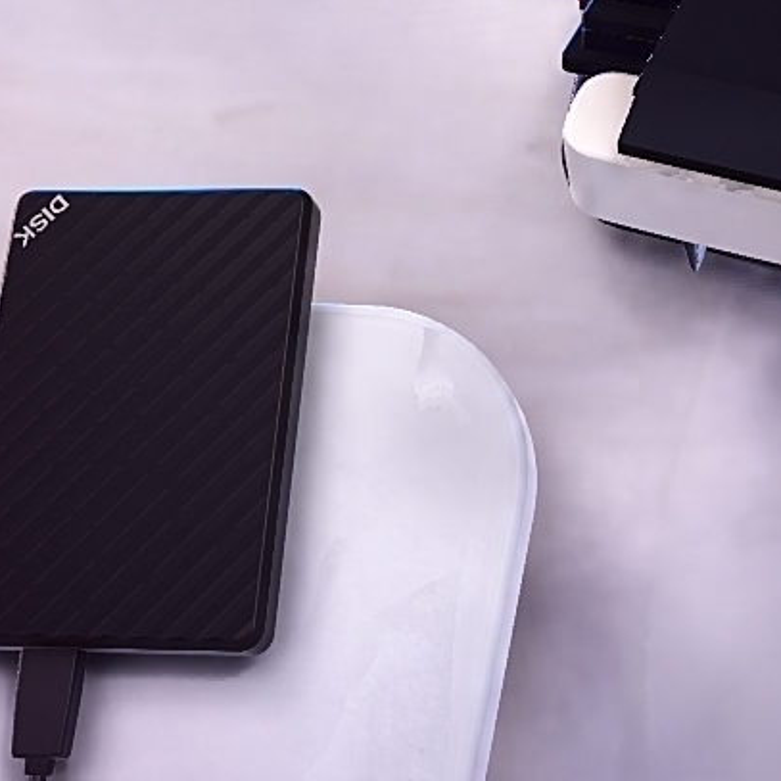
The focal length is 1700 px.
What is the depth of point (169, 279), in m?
0.432
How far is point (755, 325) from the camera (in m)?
0.487
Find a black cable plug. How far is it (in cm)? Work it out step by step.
Pixel: (39, 739)
Edge pixels: (39, 775), (54, 648)
Apparent size = sqrt((54 - 39)^2 + (775 - 648)^2) = 128 px
Real size: about 2.9 cm
Depth = focal length * real size / apparent size = 1700 * 2.9 / 128 = 38.5 cm
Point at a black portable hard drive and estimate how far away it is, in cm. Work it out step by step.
Pixel: (98, 438)
Edge pixels: (104, 652), (156, 188)
Apparent size = sqrt((156 - 104)^2 + (652 - 188)^2) = 467 px
Real size: about 11.7 cm
Depth = focal length * real size / apparent size = 1700 * 11.7 / 467 = 42.6 cm
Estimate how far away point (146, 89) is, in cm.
53.9
